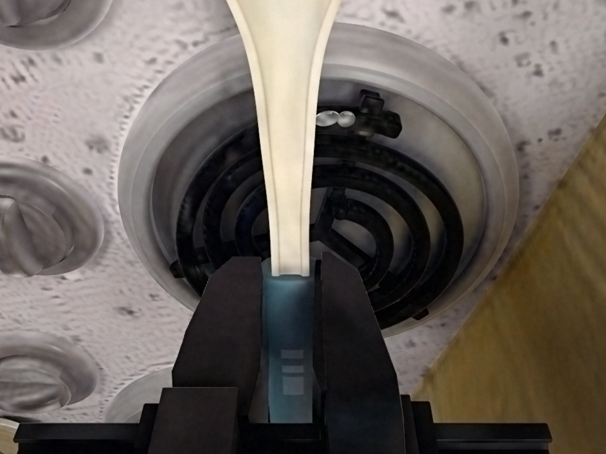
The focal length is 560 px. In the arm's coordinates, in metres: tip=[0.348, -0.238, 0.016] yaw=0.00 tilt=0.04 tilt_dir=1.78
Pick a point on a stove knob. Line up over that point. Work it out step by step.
Stove knob: pixel (10, 227)
Spot straight below the gripper: (298, 156)
Gap right in the picture ~ -0.095 m
Gap up in the picture ~ -0.022 m
Picture right, in the arm's axes = (cos(yaw), sin(yaw)) = (cos(0.00), sin(0.00)) = (1.000, 0.000)
Picture up, in the arm's axes = (-sin(yaw), cos(yaw)) = (0.000, 1.000)
Move = gap right * picture right + gap up * picture up = -0.095 * (1.000, 0.000) + (-0.022) * (0.000, 1.000) = (-0.095, -0.022) m
Goal = tip + move = (0.348, -0.238) + (-0.095, -0.022) = (0.253, -0.260) m
Length of the move = sqrt((-0.095)**2 + (-0.022)**2) = 0.098 m
Lined up to begin with (within 0.02 m)? 0.098 >= 0.02, so no
